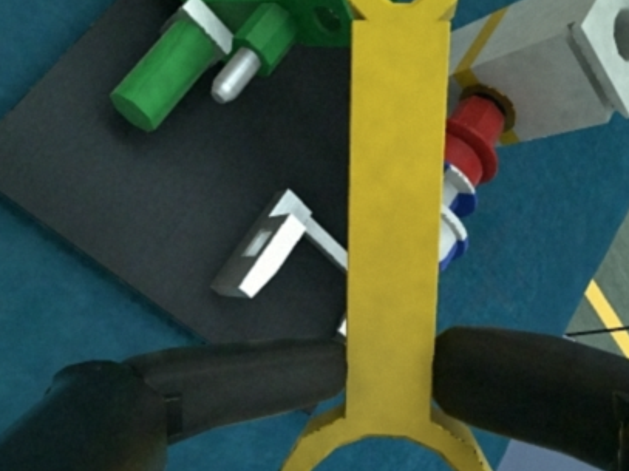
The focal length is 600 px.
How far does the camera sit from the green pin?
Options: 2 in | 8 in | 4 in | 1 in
8 in
